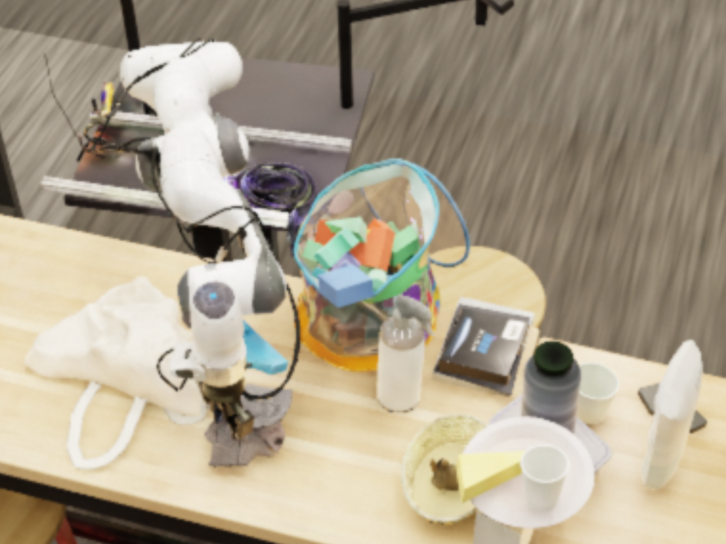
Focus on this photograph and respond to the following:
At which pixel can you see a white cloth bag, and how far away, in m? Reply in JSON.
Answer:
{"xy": [125, 359], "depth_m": 2.596}

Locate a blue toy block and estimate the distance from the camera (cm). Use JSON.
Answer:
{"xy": [346, 289], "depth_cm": 246.3}

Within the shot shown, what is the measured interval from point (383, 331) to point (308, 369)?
0.249 m

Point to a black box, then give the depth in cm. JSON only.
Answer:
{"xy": [480, 346], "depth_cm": 267.9}

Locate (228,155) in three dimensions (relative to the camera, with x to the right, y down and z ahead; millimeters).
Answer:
(-255, -221, 2656)

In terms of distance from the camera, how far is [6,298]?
9.303 feet

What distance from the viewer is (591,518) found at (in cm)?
246.5

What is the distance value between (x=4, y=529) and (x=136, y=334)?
0.555m

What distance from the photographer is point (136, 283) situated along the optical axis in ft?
9.115

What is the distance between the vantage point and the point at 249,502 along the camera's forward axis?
2488 millimetres

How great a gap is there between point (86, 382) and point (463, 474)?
806mm

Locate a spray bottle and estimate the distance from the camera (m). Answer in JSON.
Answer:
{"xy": [394, 346], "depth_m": 2.499}

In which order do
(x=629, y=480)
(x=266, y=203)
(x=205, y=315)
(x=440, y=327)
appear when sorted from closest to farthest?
1. (x=205, y=315)
2. (x=629, y=480)
3. (x=440, y=327)
4. (x=266, y=203)

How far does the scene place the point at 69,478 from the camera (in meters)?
2.525

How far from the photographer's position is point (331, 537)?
2437mm

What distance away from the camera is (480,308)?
2.785 meters

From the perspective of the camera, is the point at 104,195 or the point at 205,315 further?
the point at 104,195

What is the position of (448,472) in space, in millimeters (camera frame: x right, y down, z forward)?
(149, 353, 2477)

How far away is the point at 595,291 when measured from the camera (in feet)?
13.822

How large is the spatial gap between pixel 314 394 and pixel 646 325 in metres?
1.721
